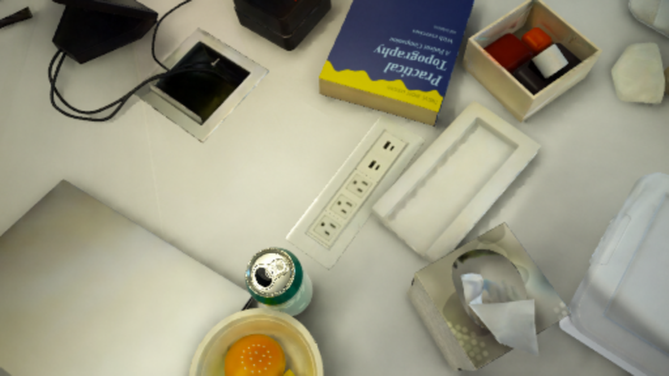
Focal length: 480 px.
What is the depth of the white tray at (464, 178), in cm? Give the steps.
Physical size: about 22.3 cm
Edge pixels: (402, 240), (505, 121)
Apparent size = sqrt((505 - 402)^2 + (240 - 121)^2) = 157 px
Distance from the camera = focal length * physical size / apparent size = 480 * 22.3 / 157 = 68.2 cm
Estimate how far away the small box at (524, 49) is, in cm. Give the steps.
Physical size: about 14.5 cm
Edge pixels: (495, 20), (565, 91)
Apparent size = sqrt((565 - 495)^2 + (91 - 20)^2) = 100 px
Distance from the camera = focal length * physical size / apparent size = 480 * 14.5 / 100 = 69.6 cm
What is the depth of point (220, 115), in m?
0.743
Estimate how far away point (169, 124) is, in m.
0.746
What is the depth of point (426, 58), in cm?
70.1
